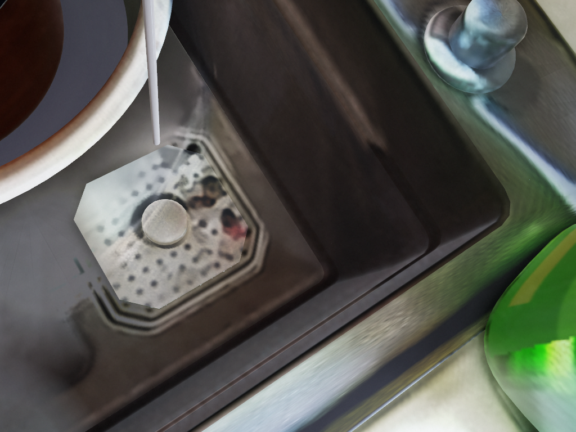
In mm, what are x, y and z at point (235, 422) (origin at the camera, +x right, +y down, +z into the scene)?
(-17, 68, 177)

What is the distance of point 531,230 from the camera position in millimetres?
220

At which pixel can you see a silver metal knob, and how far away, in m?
(485, 39), 0.215 m

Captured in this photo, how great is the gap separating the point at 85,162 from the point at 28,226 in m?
0.061

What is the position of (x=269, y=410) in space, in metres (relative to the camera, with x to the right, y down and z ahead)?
(-0.006, 0.065, 0.179)

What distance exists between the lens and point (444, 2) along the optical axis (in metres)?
0.242

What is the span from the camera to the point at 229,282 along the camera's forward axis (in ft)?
1.313

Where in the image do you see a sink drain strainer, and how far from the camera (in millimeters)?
(151, 242), 394 millimeters

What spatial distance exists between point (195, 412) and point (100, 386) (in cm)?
16.7

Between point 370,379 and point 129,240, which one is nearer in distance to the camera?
point 370,379

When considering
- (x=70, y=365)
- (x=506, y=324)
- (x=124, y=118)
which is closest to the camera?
(x=506, y=324)

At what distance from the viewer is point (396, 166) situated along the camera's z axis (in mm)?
281

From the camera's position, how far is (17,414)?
34.8 centimetres

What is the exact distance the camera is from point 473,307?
0.202m

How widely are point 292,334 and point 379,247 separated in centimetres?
8.6

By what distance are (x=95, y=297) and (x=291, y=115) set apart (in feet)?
0.609

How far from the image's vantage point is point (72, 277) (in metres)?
0.380

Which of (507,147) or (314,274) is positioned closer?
(507,147)

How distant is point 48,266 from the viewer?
37.8cm
